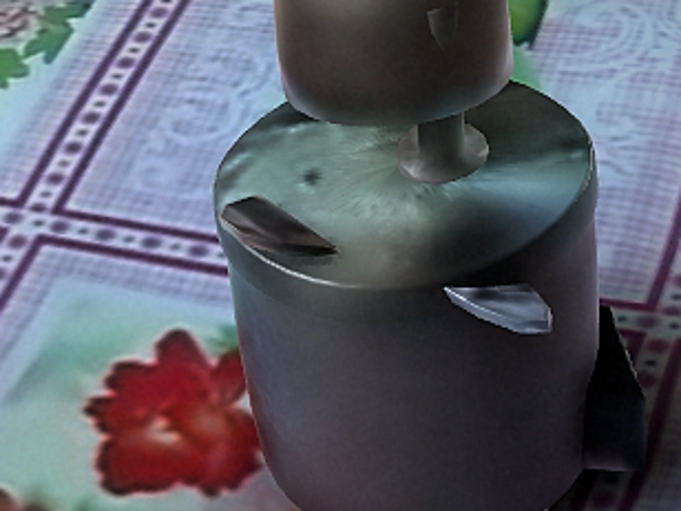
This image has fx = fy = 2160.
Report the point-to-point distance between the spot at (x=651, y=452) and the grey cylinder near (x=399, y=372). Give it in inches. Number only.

2.3

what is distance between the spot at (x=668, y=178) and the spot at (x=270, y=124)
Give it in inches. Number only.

3.9

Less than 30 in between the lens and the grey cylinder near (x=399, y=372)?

yes

